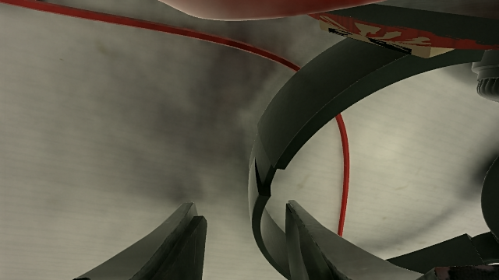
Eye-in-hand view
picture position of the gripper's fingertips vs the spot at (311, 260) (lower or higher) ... higher
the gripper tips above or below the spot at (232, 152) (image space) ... below
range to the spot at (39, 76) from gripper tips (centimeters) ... 8.2
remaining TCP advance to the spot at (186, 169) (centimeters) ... 1.0
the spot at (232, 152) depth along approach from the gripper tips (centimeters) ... 1.5
